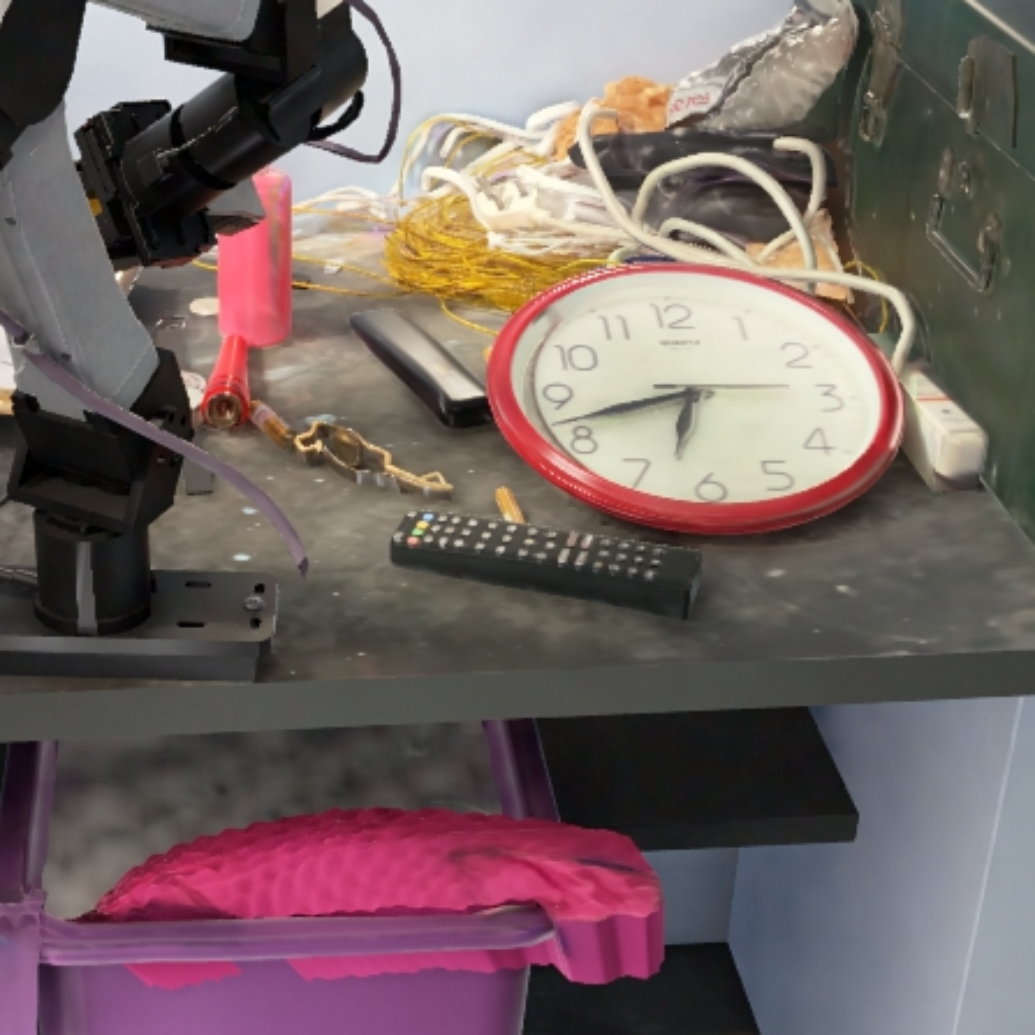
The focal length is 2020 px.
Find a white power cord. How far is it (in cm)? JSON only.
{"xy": [515, 209], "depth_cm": 152.0}
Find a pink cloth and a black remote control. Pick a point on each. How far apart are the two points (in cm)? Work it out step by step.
Pink cloth: pixel (591, 945), depth ≈ 115.3 cm
Black remote control: pixel (628, 566), depth ≈ 116.9 cm
Offset across the image ≈ 21.6 cm
Depth offset = 116.9 - 115.3 = 1.6 cm
Straight-line distance = √(offset across the image² + depth offset²) = √(21.6² + 1.6²) = 21.7 cm
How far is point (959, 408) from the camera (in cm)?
131.2
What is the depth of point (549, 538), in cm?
119.6
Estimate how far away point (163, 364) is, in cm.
106.3
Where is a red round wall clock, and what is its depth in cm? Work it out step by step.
Location: (677, 394)
Opposite edges: (489, 398), (902, 398)
Span in the image = 902 - 489 = 413 px
Actual span ≈ 26.7 cm
Depth = focal length × actual span / span in the image = 2020 × 26.7 / 413 = 130.6 cm
